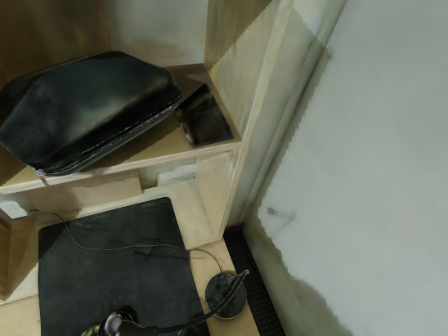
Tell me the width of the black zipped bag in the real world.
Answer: roughly 222 mm
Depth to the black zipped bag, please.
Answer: roughly 342 mm
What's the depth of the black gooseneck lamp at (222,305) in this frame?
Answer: roughly 388 mm
